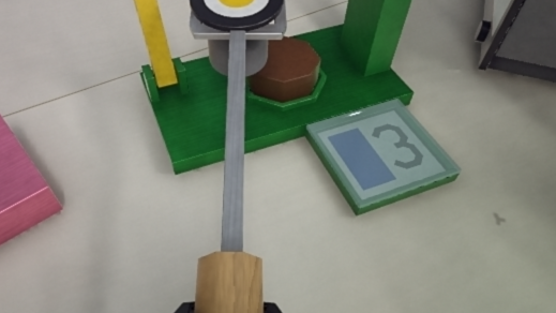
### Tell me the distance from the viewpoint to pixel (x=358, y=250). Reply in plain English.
Pixel (x=358, y=250) is at a depth of 0.212 meters.

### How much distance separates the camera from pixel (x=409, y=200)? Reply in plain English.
The scene depth at pixel (x=409, y=200) is 0.234 meters.

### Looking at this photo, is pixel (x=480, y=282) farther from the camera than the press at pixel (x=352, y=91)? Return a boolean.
false

